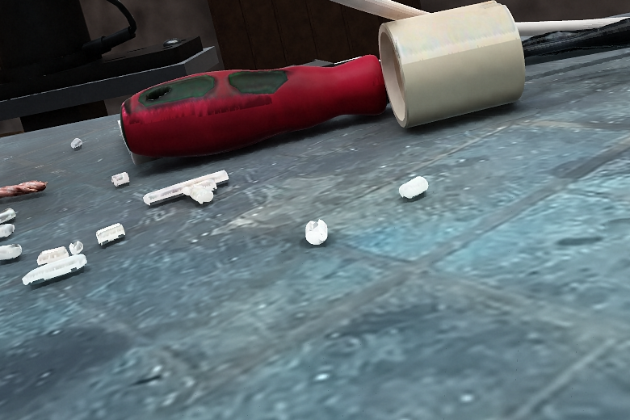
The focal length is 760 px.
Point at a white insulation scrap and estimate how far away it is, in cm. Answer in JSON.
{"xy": [71, 262], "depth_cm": 18.4}
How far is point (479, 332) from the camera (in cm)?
11.9
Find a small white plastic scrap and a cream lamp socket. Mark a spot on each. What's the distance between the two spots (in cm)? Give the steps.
Small white plastic scrap: pixel (221, 176), depth: about 23.3 cm
Cream lamp socket: pixel (437, 51), depth: about 23.4 cm
Offset in the image plane: about 7.6 cm
Depth offset = 23.4 - 23.3 = 0.1 cm
Distance = sqrt(offset in the image plane^2 + depth offset^2) = sqrt(7.6^2 + 0.1^2) = 7.6 cm
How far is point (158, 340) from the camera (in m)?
0.141
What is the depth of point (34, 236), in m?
0.226
